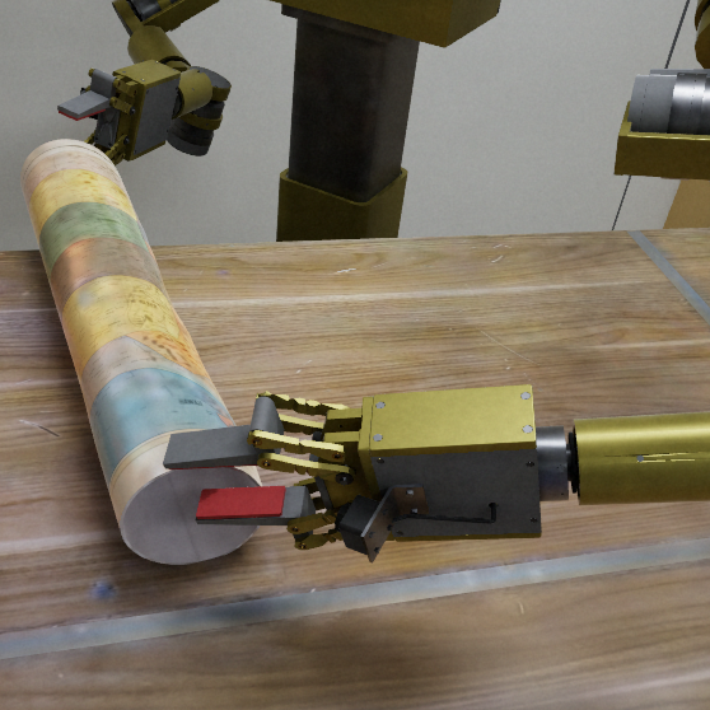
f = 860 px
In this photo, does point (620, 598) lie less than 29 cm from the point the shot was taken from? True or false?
False.

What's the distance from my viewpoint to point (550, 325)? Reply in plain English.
The range from the camera to point (550, 325) is 86.8 cm.

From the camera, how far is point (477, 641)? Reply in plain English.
In camera coordinates, point (477, 641) has a depth of 56.3 cm.

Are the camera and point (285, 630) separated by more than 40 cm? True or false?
True.

